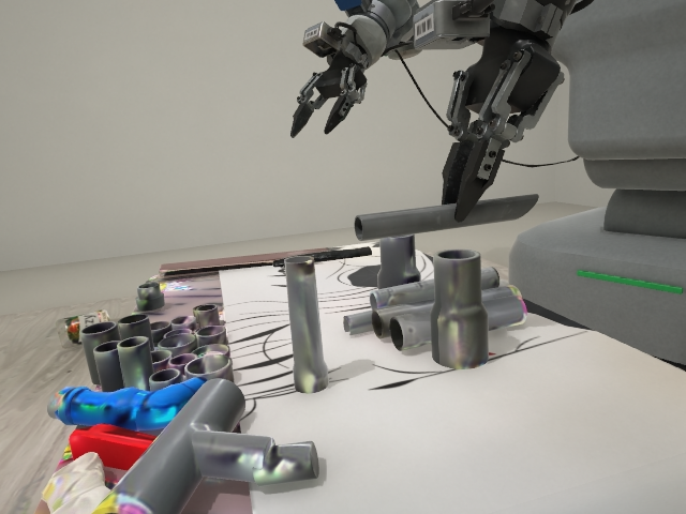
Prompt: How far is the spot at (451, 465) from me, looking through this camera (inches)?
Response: 9.8 inches

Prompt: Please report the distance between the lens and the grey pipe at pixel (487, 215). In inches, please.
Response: 14.5 inches

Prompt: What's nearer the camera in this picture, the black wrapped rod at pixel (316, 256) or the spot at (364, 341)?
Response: The spot at (364, 341)

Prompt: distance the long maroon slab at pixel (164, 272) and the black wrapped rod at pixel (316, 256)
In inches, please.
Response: 8.5 inches

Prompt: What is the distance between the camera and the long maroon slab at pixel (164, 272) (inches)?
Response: 26.2 inches

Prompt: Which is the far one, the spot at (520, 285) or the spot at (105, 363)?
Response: The spot at (520, 285)

